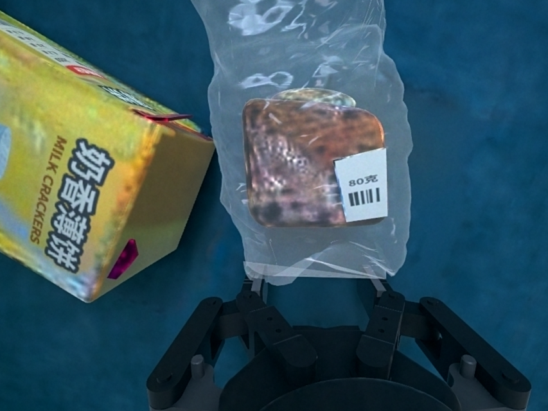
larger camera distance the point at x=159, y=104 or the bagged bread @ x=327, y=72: the point at x=159, y=104
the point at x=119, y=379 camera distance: 0.243 meters
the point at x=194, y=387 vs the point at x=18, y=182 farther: the point at x=18, y=182
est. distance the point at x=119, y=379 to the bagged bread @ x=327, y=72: 0.279 meters
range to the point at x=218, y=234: 0.209 meters
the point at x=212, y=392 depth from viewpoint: 0.107 meters
